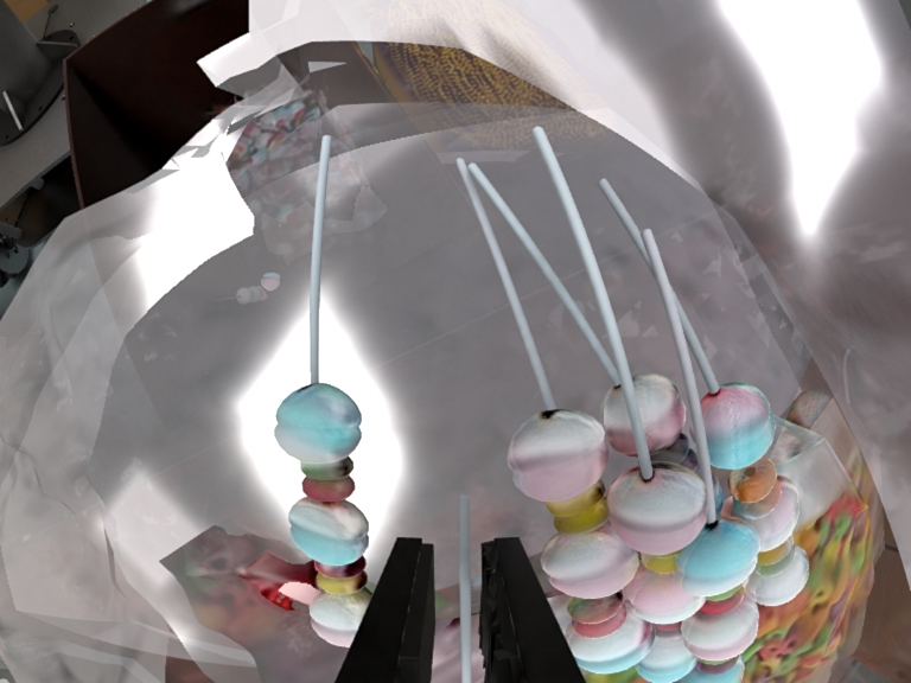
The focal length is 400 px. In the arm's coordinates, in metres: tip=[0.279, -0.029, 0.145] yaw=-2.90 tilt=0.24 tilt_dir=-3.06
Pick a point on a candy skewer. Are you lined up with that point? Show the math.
Candy skewer: at (465, 642)
Going straight down, the gripper lands at: (426, 518)
Offset right in the image ≈ 0.007 m
Offset up in the image ≈ -0.035 m
Image right, in the arm's axes = (cos(yaw), sin(yaw)) = (cos(-2.90), sin(-2.90)) = (-0.971, -0.239)
Image up, in the arm's axes = (-sin(yaw), cos(yaw)) = (0.239, -0.971)
Move = offset right * image right + offset up * image up = 0.007 * (-0.971, -0.239) + (-0.035) * (0.239, -0.971) = (-0.015, 0.032) m
New position = tip + move = (0.279, -0.029) + (-0.015, 0.032) = (0.264, 0.003) m
Distance to move = sqrt((-0.015)^2 + 0.032^2) = 0.035 m
Lined up (within 0.02 m)? 0.035 >= 0.02, so no
